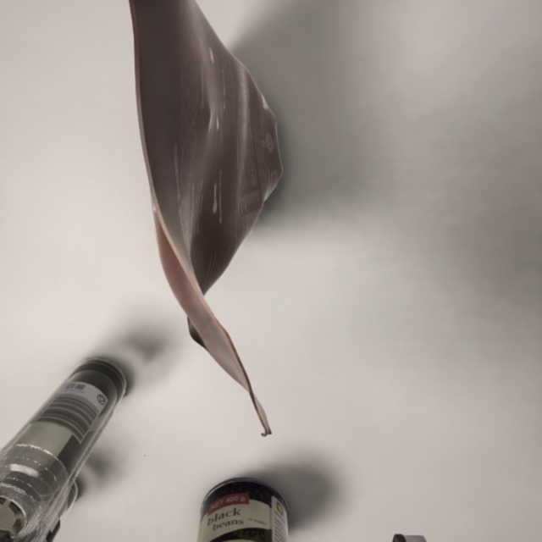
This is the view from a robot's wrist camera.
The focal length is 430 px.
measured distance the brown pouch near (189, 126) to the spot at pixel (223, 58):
6.5 centimeters
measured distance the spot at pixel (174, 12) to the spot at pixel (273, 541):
33.0 centimeters
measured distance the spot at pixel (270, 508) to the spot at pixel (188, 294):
25.3 centimeters
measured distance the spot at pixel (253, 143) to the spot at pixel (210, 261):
7.9 centimeters
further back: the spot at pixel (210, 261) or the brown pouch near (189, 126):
the spot at pixel (210, 261)
